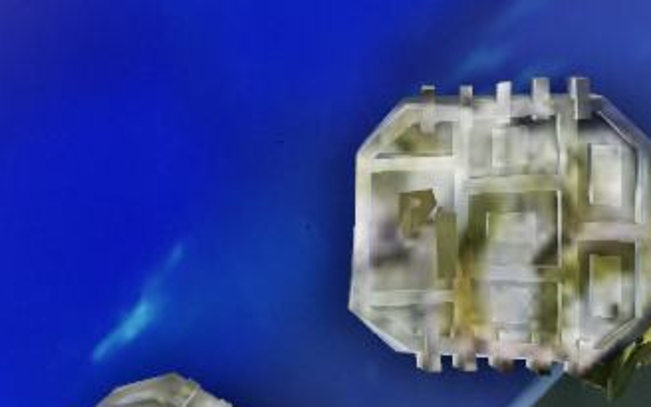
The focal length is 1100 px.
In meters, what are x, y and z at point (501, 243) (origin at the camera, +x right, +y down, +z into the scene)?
(0.027, 0.006, 0.169)

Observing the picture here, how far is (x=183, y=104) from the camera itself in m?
0.181

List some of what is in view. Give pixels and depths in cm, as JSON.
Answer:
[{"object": "whitish block", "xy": [515, 201], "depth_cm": 16.9}]

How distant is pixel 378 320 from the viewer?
16.5cm

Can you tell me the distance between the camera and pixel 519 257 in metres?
0.169

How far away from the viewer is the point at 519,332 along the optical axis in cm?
17.0

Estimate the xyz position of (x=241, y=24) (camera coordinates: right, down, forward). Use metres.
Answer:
(-0.014, -0.029, 0.179)

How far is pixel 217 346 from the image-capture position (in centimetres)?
18.3

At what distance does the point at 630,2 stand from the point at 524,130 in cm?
3.0

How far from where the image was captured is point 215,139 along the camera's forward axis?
18.1 centimetres

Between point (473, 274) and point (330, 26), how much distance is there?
47mm

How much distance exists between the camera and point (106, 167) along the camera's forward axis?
0.599 ft

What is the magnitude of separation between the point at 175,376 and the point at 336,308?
0.092ft

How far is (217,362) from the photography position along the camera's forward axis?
0.183m
